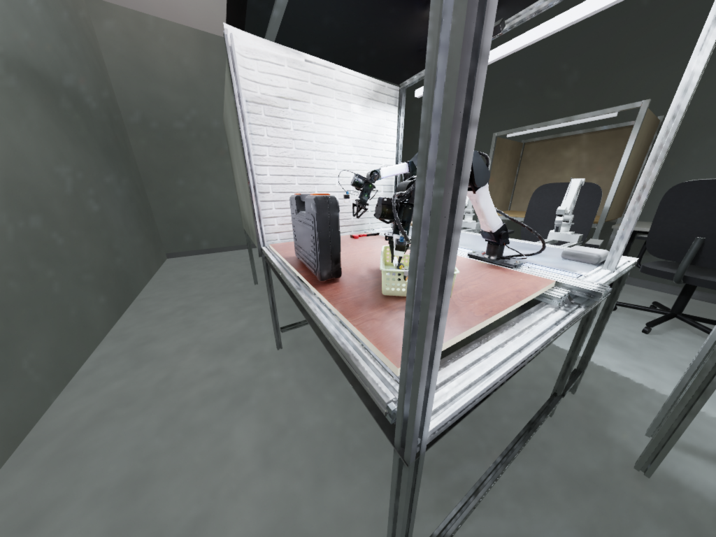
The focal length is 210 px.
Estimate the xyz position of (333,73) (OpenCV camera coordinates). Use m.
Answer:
(-0.136, -1.100, 1.201)

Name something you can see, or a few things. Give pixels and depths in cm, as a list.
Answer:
- black tool case (322, 237): 65.2 cm

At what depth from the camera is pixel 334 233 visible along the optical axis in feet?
2.187

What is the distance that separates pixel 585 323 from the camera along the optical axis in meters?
0.885

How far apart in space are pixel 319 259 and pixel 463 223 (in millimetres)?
1551

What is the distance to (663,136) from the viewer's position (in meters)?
0.654

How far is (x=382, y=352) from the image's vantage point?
0.401 m

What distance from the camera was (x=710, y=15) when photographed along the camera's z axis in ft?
1.837

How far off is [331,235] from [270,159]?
813 millimetres

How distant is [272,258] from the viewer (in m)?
1.025

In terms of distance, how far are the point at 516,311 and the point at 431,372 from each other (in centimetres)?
61.1

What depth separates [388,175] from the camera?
1.242 metres

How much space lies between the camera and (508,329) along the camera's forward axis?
1.816 feet

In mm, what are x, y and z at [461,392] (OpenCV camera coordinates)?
(190, 227, 390)

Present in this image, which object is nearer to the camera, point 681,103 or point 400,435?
point 400,435

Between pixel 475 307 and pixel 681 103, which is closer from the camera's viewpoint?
pixel 475 307

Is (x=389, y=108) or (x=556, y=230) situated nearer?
(x=556, y=230)

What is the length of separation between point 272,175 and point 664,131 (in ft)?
4.985
